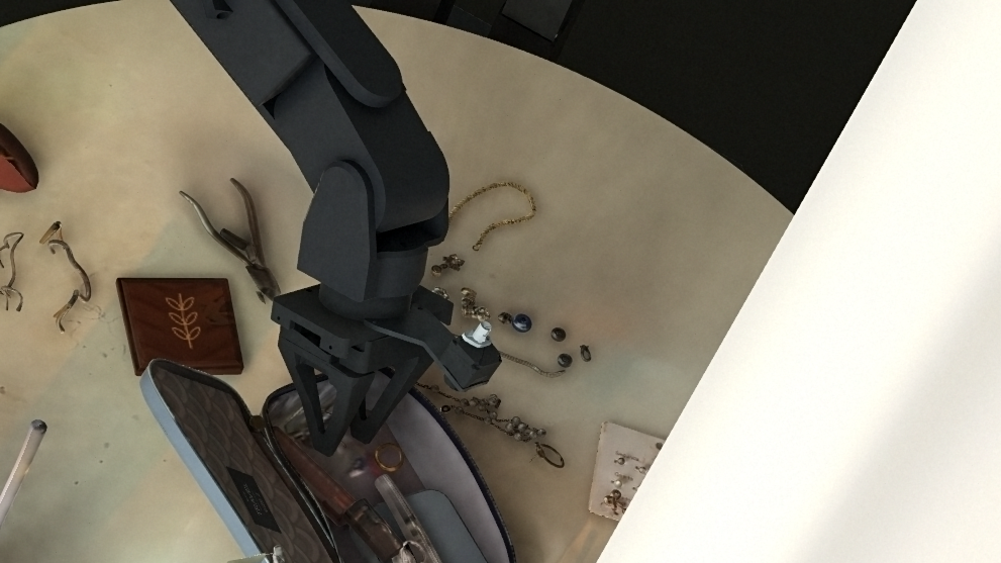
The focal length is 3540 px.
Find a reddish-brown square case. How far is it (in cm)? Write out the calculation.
Location: (159, 305)
Edge pixels: (125, 327), (236, 325)
Apparent size = √((236 − 125)² + (327 − 325)²) = 111 px
Actual size ≈ 7.4 cm
Distance from the camera = focal length × actual size / apparent size = 3540 × 7.4 / 111 = 236.0 cm
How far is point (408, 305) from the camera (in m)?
2.185
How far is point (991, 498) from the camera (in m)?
1.451
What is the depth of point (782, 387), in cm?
139.5
